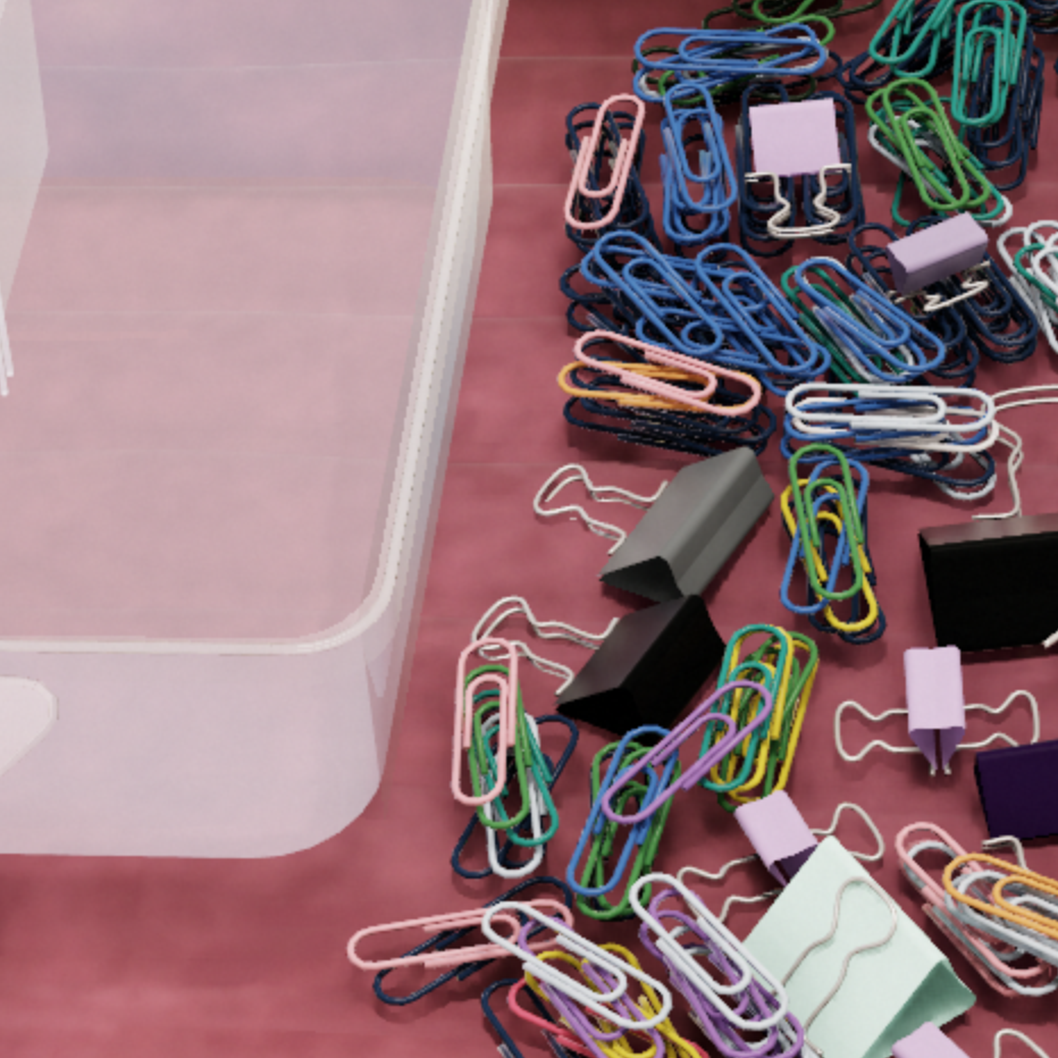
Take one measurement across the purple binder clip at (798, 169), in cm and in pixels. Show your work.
Real size ≈ 1.6 cm
Opposite edges: (744, 175), (850, 165)
Apparent size = √((850 − 744)² + (175 − 165)²) = 106 px
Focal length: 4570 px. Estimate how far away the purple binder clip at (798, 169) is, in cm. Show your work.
Distance = focal length × real size / apparent size = 4570 × 1.6 / 106 = 69.0 cm
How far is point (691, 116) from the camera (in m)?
0.689
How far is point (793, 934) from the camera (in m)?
0.577
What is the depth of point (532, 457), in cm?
65.5
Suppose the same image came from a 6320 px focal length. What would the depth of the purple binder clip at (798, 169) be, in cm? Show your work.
Distance = focal length × real size / apparent size = 6320 × 1.6 / 106 = 95.4 cm
